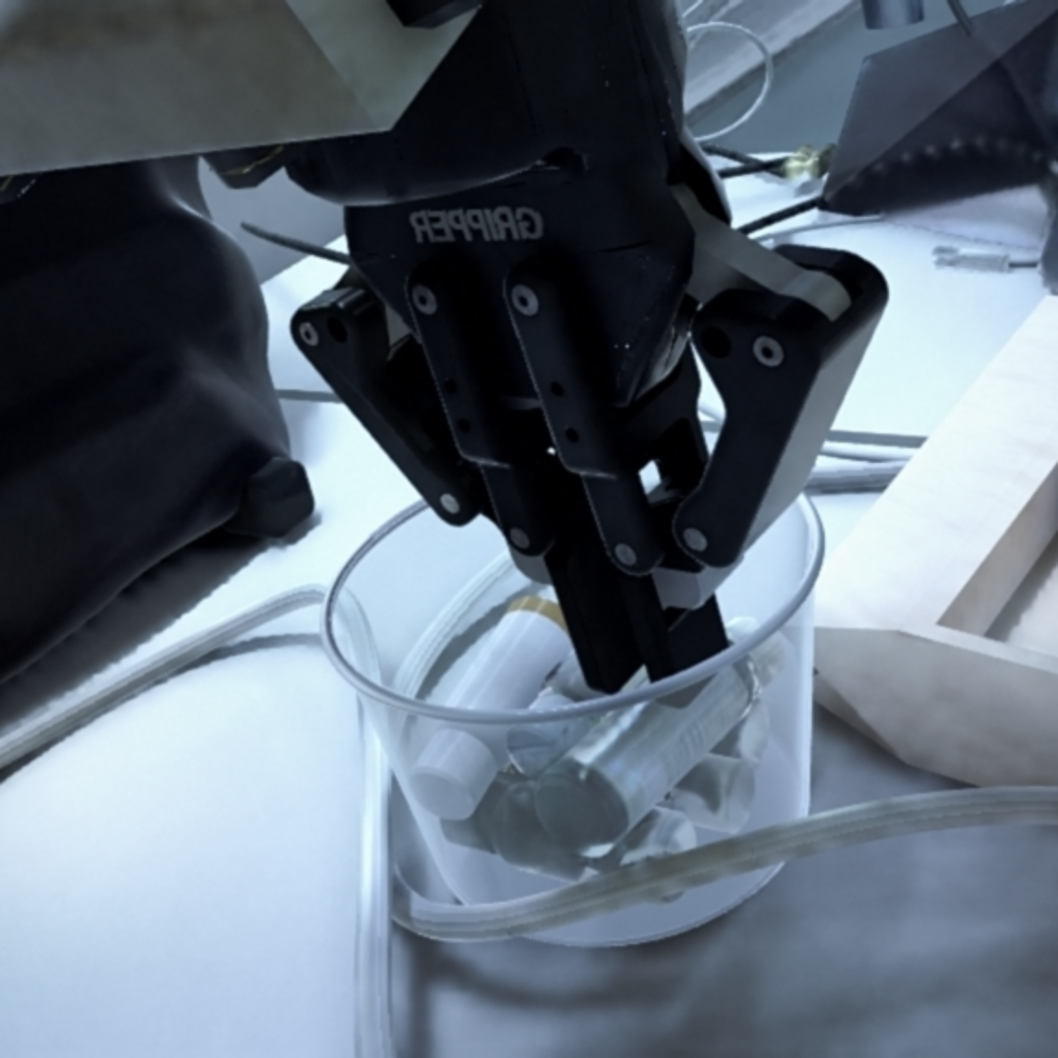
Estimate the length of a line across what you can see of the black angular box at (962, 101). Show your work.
True size ≈ 9.9 cm
Opposite edges: (935, 231), (981, 12)
Size in pixels = √((981 - 935)² + (231 - 12)²) = 224 px
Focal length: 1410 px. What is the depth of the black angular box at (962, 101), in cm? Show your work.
Depth = focal length · true size / size in pixels = 1410 · 9.9 / 224 = 62.3 cm
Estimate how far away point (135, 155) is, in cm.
16.3
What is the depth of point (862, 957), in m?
0.303
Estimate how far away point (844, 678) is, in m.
0.352
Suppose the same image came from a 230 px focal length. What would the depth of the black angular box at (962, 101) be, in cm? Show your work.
Depth = focal length · true size / size in pixels = 230 · 9.9 / 224 = 10.2 cm
